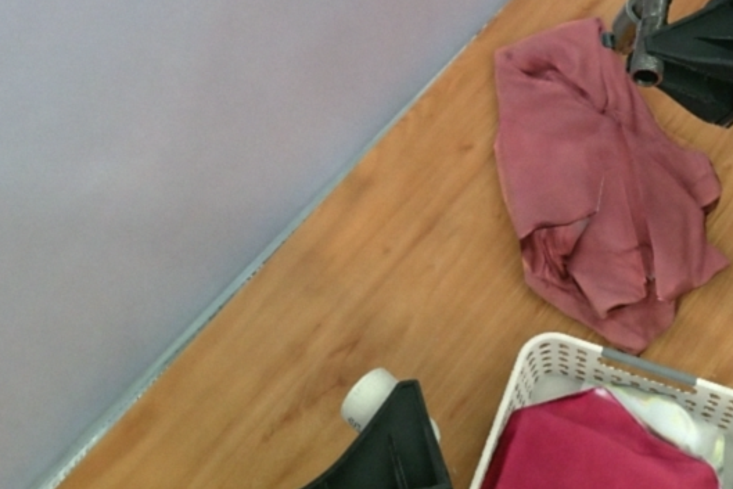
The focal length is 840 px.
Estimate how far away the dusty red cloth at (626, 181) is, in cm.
87.6
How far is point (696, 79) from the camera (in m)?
0.55
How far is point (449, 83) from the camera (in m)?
0.99
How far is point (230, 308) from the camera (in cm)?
87.4
